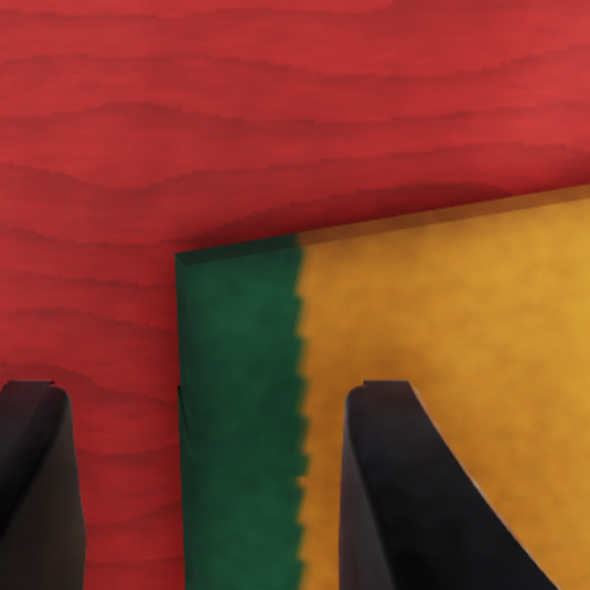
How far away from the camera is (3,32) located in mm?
105

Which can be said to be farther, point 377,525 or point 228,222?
point 228,222

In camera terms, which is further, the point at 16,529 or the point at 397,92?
the point at 397,92

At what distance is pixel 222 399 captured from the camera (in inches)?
4.49

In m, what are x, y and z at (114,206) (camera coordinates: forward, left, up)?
(0.112, 0.021, 0.010)

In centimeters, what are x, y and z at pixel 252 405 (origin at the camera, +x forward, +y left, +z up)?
(11.5, 0.5, -1.3)

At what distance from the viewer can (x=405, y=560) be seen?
66mm

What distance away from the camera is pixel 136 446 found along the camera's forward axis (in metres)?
0.119

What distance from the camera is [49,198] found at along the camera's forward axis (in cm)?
11.1

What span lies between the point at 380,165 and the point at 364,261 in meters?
0.012

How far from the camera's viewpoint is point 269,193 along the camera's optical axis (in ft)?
0.371

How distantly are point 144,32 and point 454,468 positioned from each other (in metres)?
0.060

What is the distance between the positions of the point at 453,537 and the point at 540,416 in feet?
0.178

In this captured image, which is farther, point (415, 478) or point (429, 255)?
point (429, 255)

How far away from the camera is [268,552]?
0.393 feet

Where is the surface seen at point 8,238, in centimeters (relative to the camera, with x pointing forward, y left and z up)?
(11.1, 3.3, 0.6)

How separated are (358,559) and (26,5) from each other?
0.221ft

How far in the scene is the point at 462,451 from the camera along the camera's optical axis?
11.9 cm

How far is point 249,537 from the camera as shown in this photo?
0.119 metres

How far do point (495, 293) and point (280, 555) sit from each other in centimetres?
4.1

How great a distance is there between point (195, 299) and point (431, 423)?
0.123 ft
